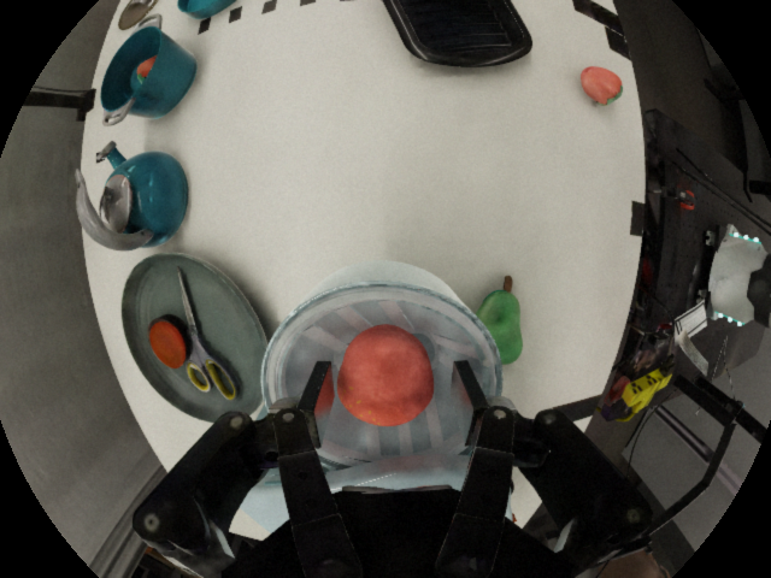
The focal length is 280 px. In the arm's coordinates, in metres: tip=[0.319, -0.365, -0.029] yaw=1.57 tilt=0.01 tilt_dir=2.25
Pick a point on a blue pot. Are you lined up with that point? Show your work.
Blue pot: at (169, 83)
Spot straight below the gripper: (390, 349)
Gap right in the image ≈ -0.251 m
Gap up in the image ≈ 0.254 m
Image right, in the arm's axes = (cos(yaw), sin(yaw)) = (cos(1.57), sin(1.57)) = (0.001, 1.000)
Image up, in the arm's axes = (-sin(yaw), cos(yaw)) = (-1.000, 0.001)
Move = gap right × image right + gap up × image up = -0.251 × (0.001, 1.000) + 0.254 × (-1.000, 0.001) = (-0.254, -0.251) m
New position = tip + move = (0.319, -0.365) + (-0.254, -0.251) = (0.065, -0.616) m
Distance to move = √((-0.254)² + (-0.251)²) = 0.357 m
Lined up (within 0.02 m)? 0.357 ≥ 0.02, so no
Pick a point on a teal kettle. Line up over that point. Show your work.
Teal kettle: at (156, 226)
Spot straight below the gripper: (390, 349)
Gap right in the image ≈ -0.266 m
Gap up in the image ≈ 0.081 m
Image right, in the arm's axes = (cos(yaw), sin(yaw)) = (cos(1.57), sin(1.57)) = (0.001, 1.000)
Image up, in the arm's axes = (-sin(yaw), cos(yaw)) = (-1.000, 0.001)
Move = gap right × image right + gap up × image up = -0.266 × (0.001, 1.000) + 0.081 × (-1.000, 0.001) = (-0.081, -0.266) m
New position = tip + move = (0.319, -0.365) + (-0.081, -0.266) = (0.238, -0.631) m
Distance to move = √((-0.081)² + (-0.266)²) = 0.278 m
Already lined up (within 0.02 m)? 0.278 ≥ 0.02, so no
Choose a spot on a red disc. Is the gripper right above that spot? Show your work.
Red disc: at (177, 348)
Spot straight below the gripper: (390, 349)
Gap right in the image ≈ -0.279 m
Gap up in the image ≈ -0.080 m
Image right, in the arm's axes = (cos(yaw), sin(yaw)) = (cos(1.57), sin(1.57)) = (0.001, 1.000)
Image up, in the arm's axes = (-sin(yaw), cos(yaw)) = (-1.000, 0.001)
Move = gap right × image right + gap up × image up = -0.279 × (0.001, 1.000) + (-0.080) × (-1.000, 0.001) = (0.080, -0.279) m
New position = tip + move = (0.319, -0.365) + (0.080, -0.279) = (0.399, -0.644) m
Distance to move = √(0.080² + (-0.279)²) = 0.290 m
Lined up (within 0.02 m)? 0.290 ≥ 0.02, so no
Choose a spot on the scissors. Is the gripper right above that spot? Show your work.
Scissors: at (202, 358)
Spot straight below the gripper: (390, 349)
Gap right in the image ≈ -0.246 m
Gap up in the image ≈ -0.097 m
Image right, in the arm's axes = (cos(yaw), sin(yaw)) = (cos(1.57), sin(1.57)) = (0.001, 1.000)
Image up, in the arm's axes = (-sin(yaw), cos(yaw)) = (-1.000, 0.001)
Move = gap right × image right + gap up × image up = -0.246 × (0.001, 1.000) + (-0.097) × (-1.000, 0.001) = (0.097, -0.246) m
New position = tip + move = (0.319, -0.365) + (0.097, -0.246) = (0.416, -0.611) m
Distance to move = √(0.097² + (-0.246)²) = 0.264 m
Lined up (within 0.02 m)? 0.264 ≥ 0.02, so no
